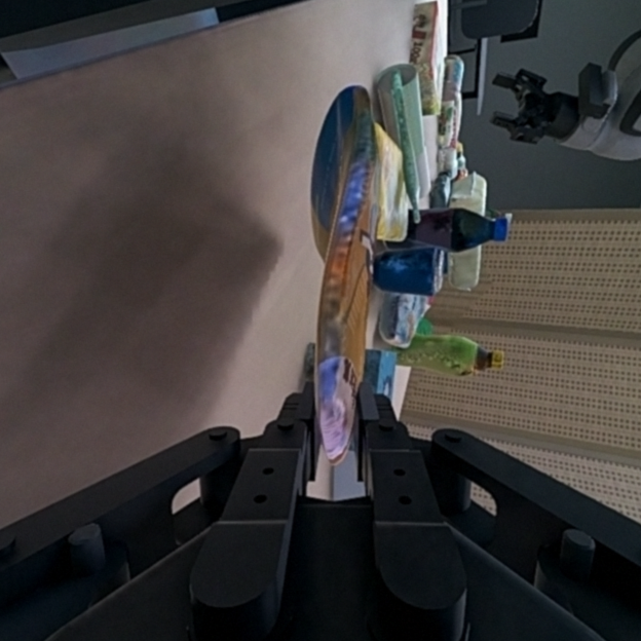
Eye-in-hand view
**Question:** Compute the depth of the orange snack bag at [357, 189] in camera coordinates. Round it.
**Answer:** 14 centimeters

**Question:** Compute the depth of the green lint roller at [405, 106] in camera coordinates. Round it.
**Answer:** 44 centimeters

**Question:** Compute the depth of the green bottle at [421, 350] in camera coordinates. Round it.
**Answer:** 63 centimeters

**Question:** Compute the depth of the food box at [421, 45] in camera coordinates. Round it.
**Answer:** 59 centimeters

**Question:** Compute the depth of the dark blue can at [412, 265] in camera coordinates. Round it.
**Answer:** 47 centimeters

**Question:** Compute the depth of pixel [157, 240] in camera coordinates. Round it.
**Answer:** 17 centimeters

